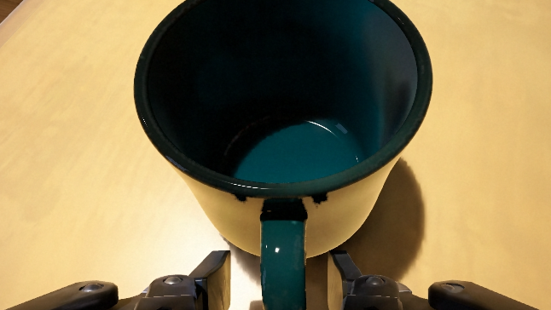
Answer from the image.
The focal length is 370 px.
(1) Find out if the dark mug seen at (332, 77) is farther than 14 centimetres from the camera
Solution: Yes
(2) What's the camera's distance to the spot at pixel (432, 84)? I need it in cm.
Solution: 12 centimetres
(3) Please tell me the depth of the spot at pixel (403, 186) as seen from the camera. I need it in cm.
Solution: 21 centimetres
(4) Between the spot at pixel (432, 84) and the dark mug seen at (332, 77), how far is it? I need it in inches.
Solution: 3 inches
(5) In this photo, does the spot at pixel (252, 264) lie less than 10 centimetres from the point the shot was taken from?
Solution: No
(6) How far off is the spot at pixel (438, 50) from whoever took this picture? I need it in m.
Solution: 0.26 metres
